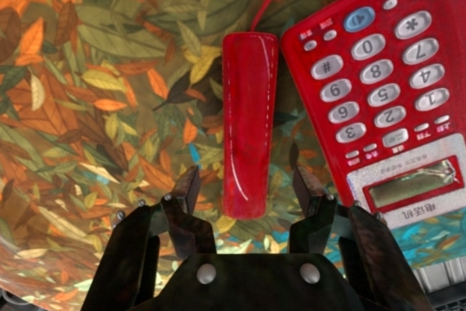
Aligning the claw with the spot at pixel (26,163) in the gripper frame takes 10.2 inches to the left and 1.6 inches down.
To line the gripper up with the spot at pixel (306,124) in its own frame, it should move 2.6 inches to the right and 0.4 inches up.
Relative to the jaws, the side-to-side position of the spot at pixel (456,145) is 6.6 inches to the right.
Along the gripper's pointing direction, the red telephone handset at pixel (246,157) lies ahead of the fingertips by 0.9 inches.
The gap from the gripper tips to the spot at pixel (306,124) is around 3.7 inches.
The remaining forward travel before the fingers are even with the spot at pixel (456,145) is 0.4 inches.
